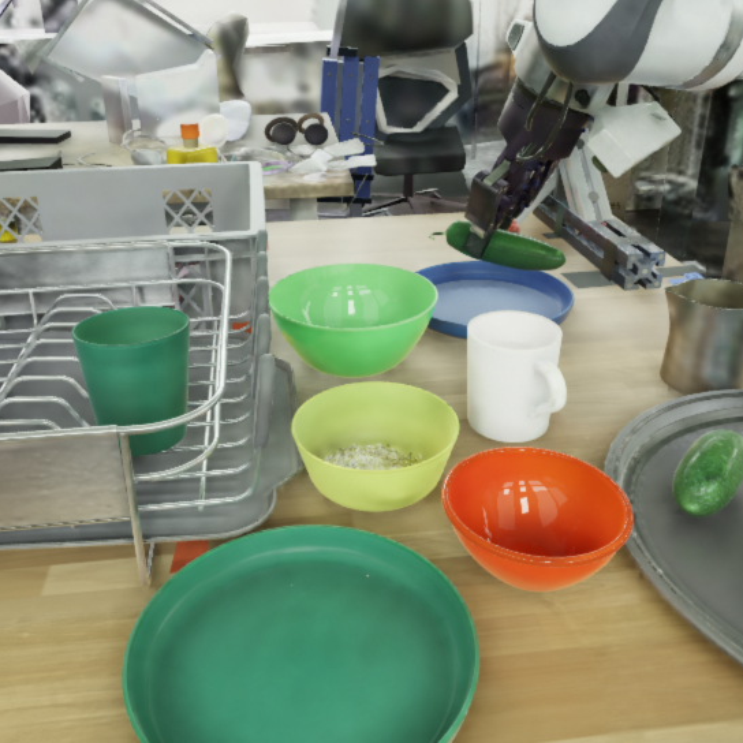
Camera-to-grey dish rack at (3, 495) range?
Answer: 0.447 metres
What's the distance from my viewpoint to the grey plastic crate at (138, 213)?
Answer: 1.003 metres
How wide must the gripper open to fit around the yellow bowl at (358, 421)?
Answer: 0.106 metres
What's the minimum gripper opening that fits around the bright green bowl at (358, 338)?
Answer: 0.137 metres
